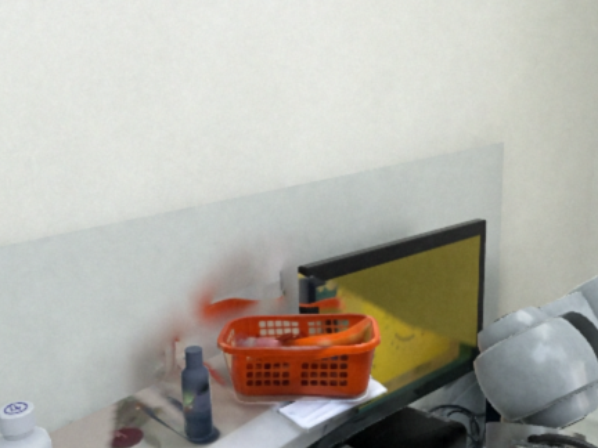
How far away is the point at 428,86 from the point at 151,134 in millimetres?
735

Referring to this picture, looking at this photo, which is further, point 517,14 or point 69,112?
point 517,14

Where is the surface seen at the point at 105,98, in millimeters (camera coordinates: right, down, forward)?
(-219, -142, 679)

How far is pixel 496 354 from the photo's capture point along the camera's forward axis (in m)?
0.511

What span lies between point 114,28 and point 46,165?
0.580 ft

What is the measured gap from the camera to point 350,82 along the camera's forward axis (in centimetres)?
106.4

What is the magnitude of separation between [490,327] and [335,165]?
564 millimetres

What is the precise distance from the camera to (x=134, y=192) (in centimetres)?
72.4

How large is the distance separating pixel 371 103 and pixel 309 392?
617 mm

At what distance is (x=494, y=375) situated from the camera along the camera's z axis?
510 millimetres

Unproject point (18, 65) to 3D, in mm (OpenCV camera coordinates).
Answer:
(-282, -159, 595)

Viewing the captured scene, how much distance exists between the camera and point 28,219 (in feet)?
2.029

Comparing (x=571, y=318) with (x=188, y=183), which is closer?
(x=571, y=318)

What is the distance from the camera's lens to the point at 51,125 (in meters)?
0.630

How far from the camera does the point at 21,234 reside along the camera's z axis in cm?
61.4

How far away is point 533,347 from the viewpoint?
0.497 metres

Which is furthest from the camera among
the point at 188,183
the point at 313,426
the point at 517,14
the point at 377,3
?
the point at 517,14
